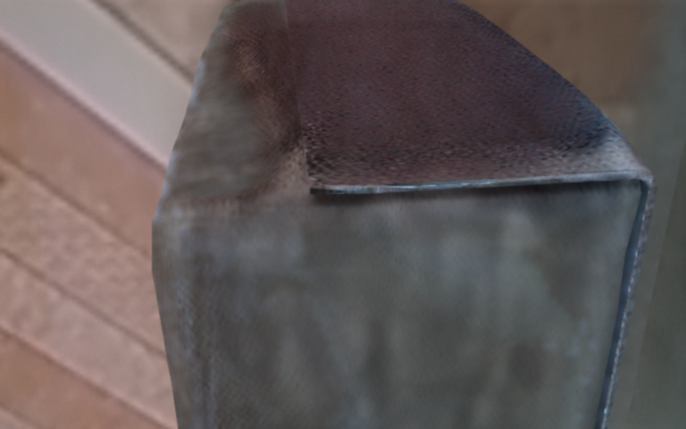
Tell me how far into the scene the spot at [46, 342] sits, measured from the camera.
Looks like 7.3 inches.
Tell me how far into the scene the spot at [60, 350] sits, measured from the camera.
Looks like 7.3 inches.
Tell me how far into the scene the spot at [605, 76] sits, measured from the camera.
Looks like 6.6 inches.
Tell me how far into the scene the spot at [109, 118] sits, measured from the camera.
Looks like 6.3 inches.
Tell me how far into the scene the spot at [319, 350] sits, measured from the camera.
Looks like 2.8 inches.
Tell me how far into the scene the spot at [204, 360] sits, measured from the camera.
Looks like 2.8 inches.
